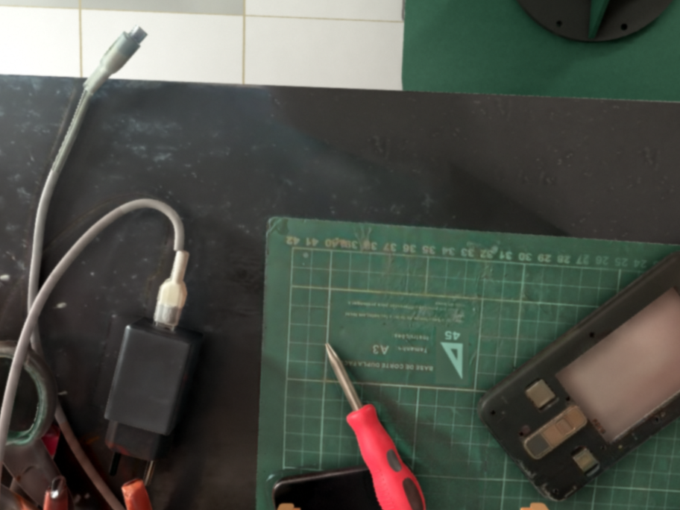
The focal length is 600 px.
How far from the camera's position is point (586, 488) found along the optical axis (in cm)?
32.1

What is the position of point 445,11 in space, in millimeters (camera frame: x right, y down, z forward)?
(143, -328, 804)

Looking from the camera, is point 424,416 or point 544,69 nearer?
point 424,416

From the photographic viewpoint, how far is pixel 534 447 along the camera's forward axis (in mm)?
311

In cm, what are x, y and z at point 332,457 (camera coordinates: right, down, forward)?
(-0.4, 11.1, 32.6)

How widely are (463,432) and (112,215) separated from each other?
0.706 feet

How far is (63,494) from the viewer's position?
29.9 cm

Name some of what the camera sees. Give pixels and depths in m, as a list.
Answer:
- white usb cable (168, 315): 0.308 m
- black charger (152, 360): 0.303 m
- black open phone (649, 358): 0.307 m

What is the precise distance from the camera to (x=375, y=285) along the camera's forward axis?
0.315m

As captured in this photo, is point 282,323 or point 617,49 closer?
point 282,323

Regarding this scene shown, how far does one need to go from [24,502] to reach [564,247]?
30.4 centimetres

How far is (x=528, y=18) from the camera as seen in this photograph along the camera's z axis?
0.799 metres

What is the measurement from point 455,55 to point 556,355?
600 millimetres

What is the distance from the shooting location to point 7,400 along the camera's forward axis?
0.960 feet

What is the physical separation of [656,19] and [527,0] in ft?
0.588

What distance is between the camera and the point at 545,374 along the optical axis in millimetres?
307

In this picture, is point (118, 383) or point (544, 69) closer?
point (118, 383)

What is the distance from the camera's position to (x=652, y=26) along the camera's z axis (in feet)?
2.597
